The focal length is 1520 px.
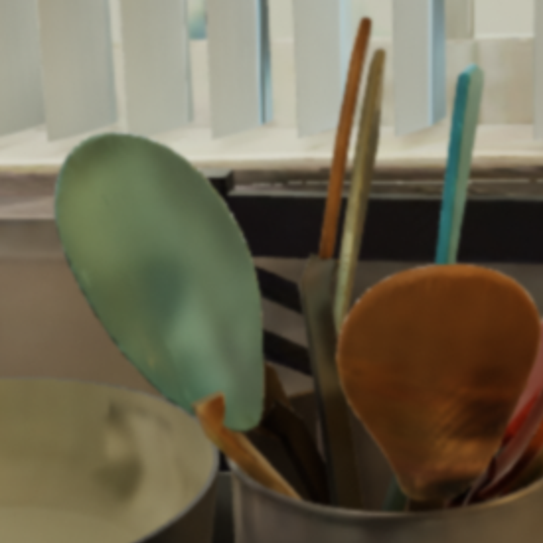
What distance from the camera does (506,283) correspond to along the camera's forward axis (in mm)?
439

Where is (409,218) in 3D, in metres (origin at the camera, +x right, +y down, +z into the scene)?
(0.103, -0.040, 1.130)

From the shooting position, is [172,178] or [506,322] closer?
[506,322]

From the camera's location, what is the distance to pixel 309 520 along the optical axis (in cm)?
53.3

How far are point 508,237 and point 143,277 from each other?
60.9 cm

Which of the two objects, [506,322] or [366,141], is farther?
[366,141]

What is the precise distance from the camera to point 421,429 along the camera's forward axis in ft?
1.578

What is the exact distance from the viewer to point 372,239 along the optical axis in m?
1.134

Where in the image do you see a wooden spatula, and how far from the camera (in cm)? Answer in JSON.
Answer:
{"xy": [336, 433], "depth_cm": 60.8}

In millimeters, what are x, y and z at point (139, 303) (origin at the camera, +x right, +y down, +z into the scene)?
(-48, 12, 559)

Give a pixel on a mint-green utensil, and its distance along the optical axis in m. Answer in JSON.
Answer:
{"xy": [153, 271], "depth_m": 0.561}

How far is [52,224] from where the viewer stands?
4.029 ft

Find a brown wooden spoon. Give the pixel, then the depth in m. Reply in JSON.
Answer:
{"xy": [512, 468], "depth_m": 0.553}

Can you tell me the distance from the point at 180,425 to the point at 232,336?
285 mm

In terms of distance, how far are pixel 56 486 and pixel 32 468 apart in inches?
0.76

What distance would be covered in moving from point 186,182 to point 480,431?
0.145 metres

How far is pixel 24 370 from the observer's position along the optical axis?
49.91 inches

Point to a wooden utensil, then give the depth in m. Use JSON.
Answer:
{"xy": [415, 358], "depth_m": 0.455}

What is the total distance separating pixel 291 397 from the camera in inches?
24.74

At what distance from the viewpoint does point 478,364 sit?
461 millimetres
